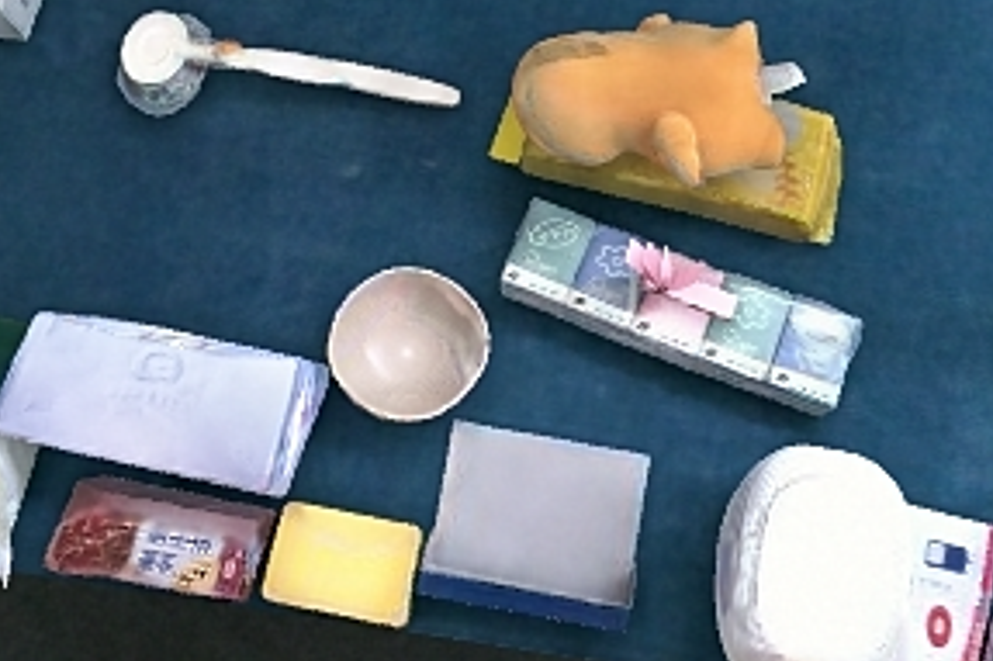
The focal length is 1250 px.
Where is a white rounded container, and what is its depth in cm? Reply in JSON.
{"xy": [804, 534], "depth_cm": 83.9}
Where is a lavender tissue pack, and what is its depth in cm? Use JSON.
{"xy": [268, 403], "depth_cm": 91.2}
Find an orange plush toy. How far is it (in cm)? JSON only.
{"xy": [693, 98], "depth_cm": 93.1}
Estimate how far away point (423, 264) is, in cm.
103.3
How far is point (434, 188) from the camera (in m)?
1.055
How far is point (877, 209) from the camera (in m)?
1.045
